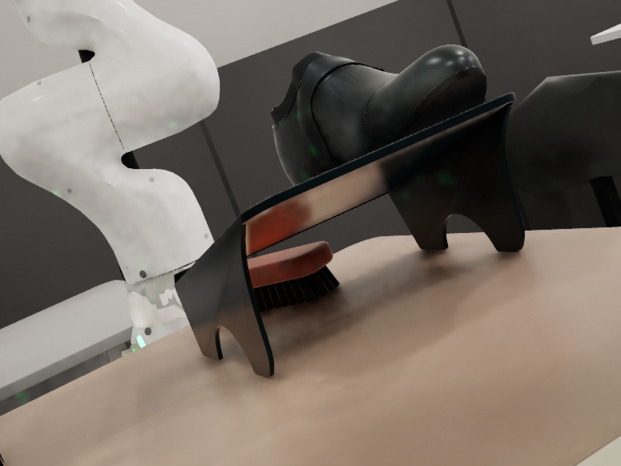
More than 50 cm between the camera and the shoe brush located at (304, 278)? Reply YES or NO.
YES

Guess how far the black stand located at (460, 177) is from the lens. In cm, please. Roughly is fine.
approx. 81 cm

The shoe brush located at (304, 278) is how far from the black stand located at (460, 177)? In cm, please. Roughly is fine.
approx. 17 cm

